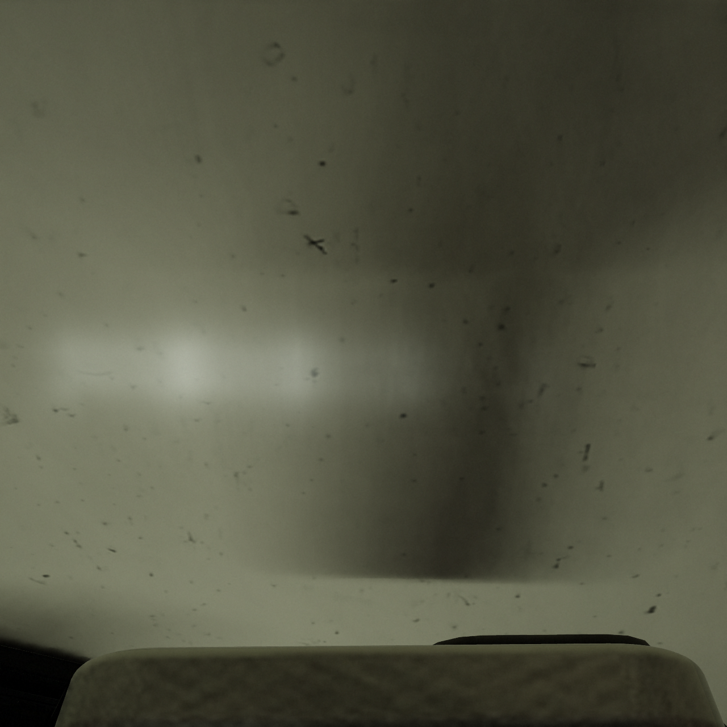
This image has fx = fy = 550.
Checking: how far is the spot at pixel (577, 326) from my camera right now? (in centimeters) 14.4 cm.
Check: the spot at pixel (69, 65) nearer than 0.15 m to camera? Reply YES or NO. YES.
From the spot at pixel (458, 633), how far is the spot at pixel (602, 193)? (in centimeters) 16.6 cm.
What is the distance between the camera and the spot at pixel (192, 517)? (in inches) 7.3 in.
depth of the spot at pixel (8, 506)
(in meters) 0.185 m.
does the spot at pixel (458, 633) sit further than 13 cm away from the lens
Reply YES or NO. YES.
